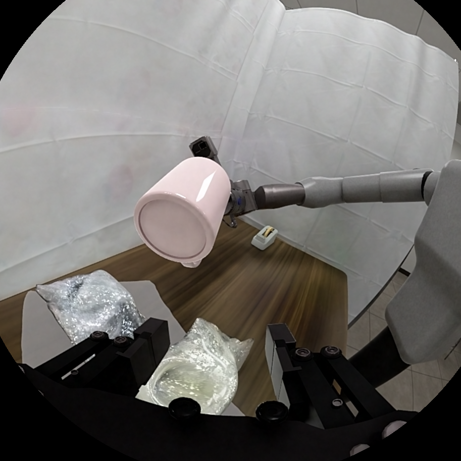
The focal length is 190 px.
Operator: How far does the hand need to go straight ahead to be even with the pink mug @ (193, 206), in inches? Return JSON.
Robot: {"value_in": 2.4}
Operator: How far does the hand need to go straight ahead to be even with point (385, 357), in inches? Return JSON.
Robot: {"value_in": 7.0}
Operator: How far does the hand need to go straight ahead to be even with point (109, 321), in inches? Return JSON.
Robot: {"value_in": 4.0}
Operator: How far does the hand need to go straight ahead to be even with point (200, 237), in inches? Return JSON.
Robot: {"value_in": 3.2}
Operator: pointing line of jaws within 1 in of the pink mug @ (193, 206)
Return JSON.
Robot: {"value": false}
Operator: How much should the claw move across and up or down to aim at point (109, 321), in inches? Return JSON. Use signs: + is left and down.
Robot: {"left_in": 6.0, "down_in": 2.7}
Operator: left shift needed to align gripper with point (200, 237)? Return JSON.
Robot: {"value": true}
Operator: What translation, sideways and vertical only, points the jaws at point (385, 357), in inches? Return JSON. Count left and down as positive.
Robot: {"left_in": -12.4, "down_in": 9.1}
